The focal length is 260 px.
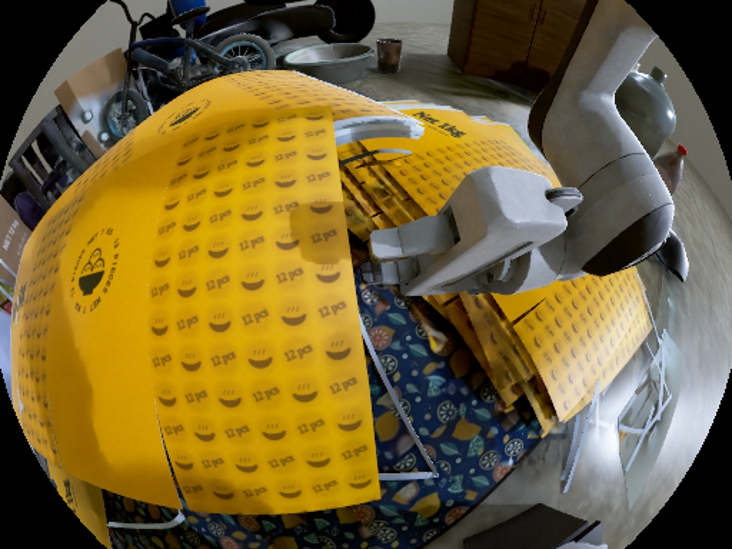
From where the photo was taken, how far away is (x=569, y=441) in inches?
11.04

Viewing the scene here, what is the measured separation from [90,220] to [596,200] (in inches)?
20.86

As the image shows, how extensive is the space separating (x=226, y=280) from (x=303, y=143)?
0.15m

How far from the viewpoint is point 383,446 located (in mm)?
311

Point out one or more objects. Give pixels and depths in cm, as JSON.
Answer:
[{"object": "yellow box sheet", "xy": [219, 298], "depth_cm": 17.9}, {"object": "white strip", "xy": [425, 473], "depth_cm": 28.1}, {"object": "grey basin", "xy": [350, 60], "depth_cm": 75.1}, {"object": "white trim scraps", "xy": [622, 416], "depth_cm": 27.4}]

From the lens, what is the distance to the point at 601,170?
0.13 meters

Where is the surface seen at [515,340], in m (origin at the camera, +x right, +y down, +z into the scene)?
(0.214, 0.095, 0.322)

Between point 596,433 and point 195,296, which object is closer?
point 195,296

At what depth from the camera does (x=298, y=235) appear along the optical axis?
0.20 m

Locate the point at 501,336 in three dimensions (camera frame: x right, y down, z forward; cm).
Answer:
(19.1, 8.8, 32.6)

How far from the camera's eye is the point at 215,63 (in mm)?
743

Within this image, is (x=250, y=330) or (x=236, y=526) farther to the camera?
(x=236, y=526)

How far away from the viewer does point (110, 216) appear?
193mm

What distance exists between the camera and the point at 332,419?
0.18 meters

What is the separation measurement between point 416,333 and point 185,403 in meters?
0.33

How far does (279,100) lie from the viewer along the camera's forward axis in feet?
0.94

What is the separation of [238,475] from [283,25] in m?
1.81

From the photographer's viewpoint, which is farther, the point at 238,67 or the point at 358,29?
the point at 358,29
